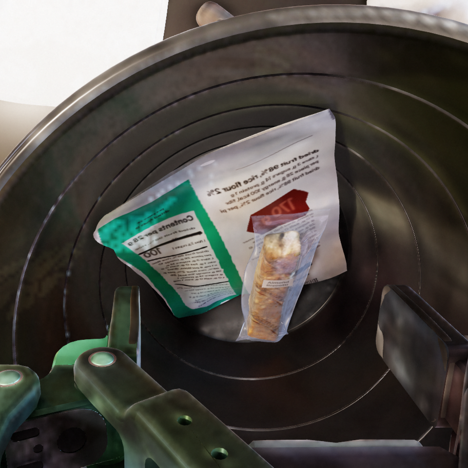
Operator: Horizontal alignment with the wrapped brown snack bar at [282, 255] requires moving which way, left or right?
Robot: right
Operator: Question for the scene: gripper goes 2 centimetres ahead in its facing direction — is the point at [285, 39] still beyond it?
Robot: yes
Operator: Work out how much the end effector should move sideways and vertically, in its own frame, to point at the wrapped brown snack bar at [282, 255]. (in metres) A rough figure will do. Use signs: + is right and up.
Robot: 0.05, -0.06
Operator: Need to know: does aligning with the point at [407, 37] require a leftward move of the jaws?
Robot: no
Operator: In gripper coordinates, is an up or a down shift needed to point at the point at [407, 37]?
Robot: up
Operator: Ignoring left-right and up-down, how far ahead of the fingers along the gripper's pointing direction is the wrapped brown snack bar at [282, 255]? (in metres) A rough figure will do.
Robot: 0.18
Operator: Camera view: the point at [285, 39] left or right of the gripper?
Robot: right
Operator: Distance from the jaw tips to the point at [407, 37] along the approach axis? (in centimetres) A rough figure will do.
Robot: 3
